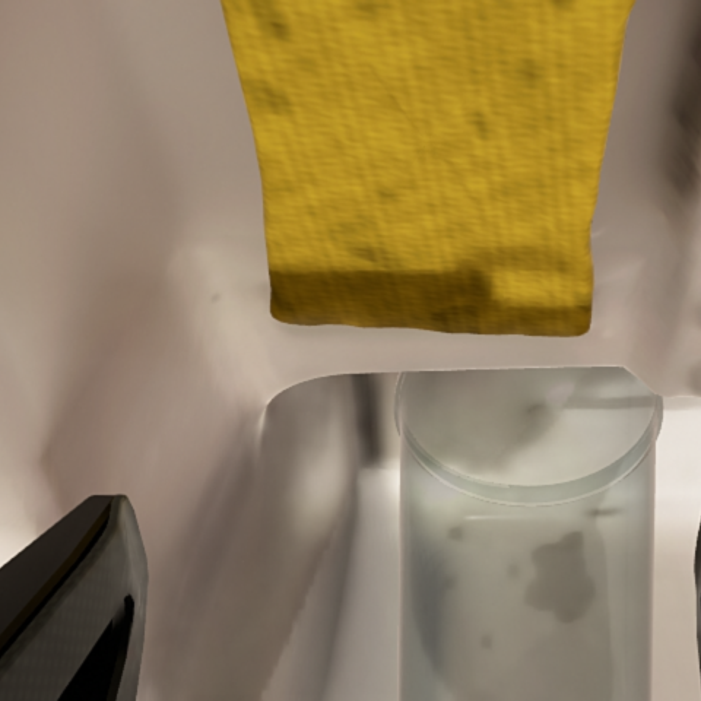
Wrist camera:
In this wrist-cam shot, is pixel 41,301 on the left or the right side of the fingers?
left
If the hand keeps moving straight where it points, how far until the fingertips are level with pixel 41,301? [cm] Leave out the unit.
4.3
